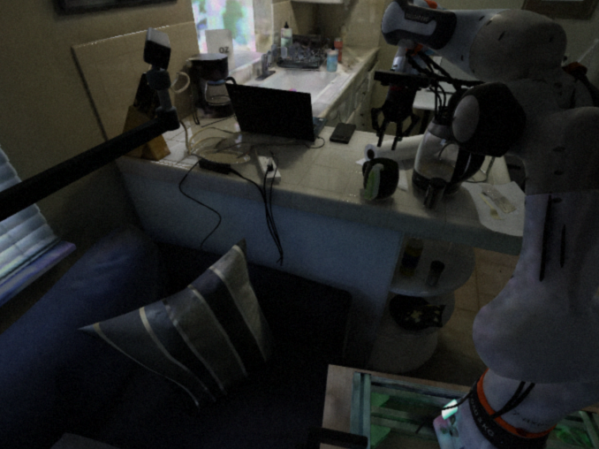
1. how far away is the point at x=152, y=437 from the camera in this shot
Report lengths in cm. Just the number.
93.4
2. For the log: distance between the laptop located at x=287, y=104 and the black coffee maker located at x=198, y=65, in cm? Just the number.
49.8
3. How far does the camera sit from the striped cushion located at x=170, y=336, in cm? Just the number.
82.3
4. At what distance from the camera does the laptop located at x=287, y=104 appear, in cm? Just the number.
121.1
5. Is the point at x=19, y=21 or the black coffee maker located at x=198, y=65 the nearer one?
point at x=19, y=21
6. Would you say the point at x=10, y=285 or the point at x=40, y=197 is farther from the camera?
point at x=10, y=285
